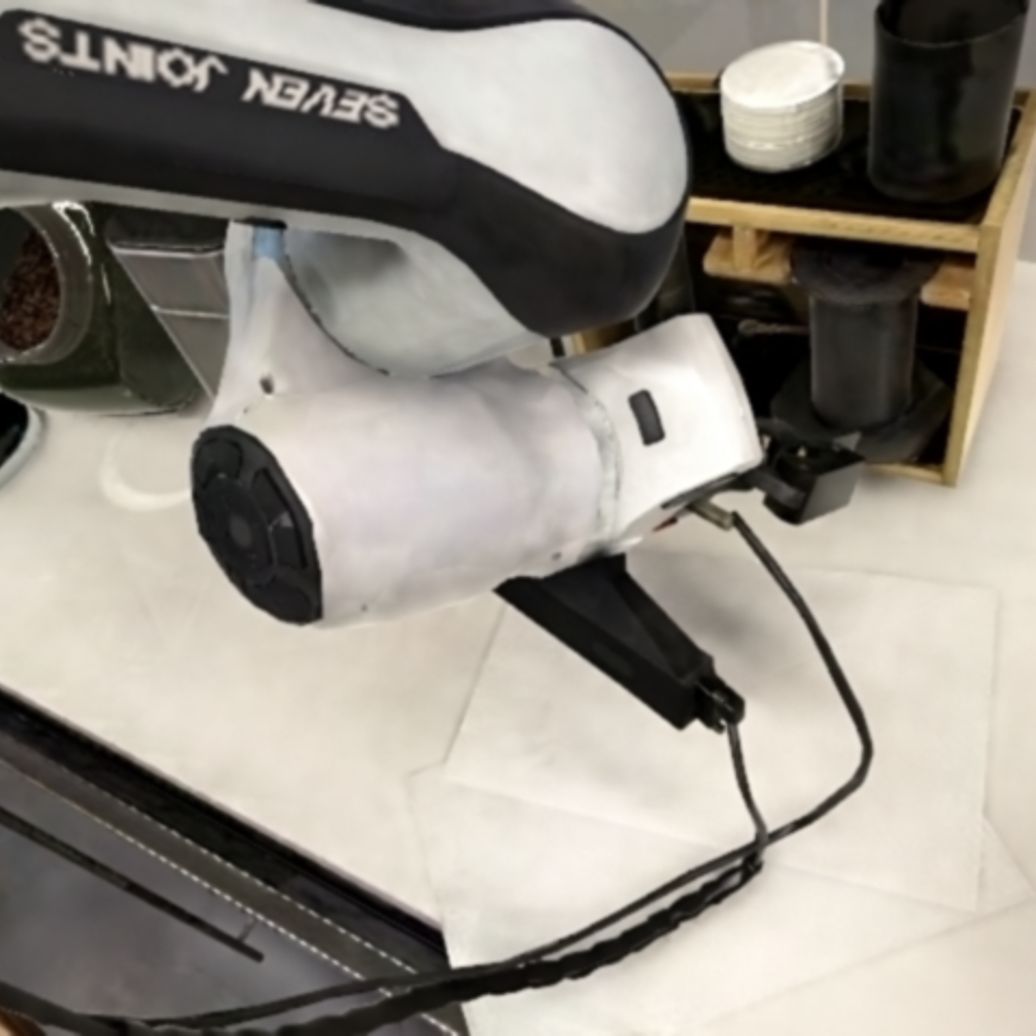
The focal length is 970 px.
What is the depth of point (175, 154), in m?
0.207
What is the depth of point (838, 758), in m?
0.522
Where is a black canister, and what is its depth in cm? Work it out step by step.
Position in the image: (952, 152)
Edge pixels: (870, 98), (1012, 104)
Size in the image = sqrt((1012 - 870)**2 + (104 - 98)**2) = 142 px
True size ~ 6.3 cm
Depth = focal length * true size / size in the image = 970 * 6.3 / 142 = 43.0 cm
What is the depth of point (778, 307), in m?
0.705
